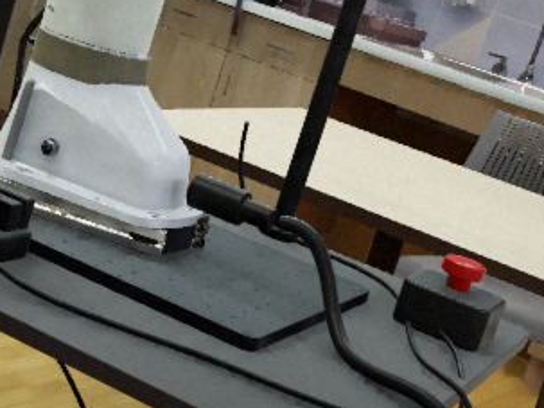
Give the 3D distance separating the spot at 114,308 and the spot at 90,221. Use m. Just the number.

0.161

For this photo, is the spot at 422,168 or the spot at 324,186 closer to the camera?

spot at 324,186

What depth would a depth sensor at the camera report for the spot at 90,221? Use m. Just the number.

1.183

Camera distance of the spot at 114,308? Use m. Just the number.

1.044

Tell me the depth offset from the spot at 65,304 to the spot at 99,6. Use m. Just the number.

0.179

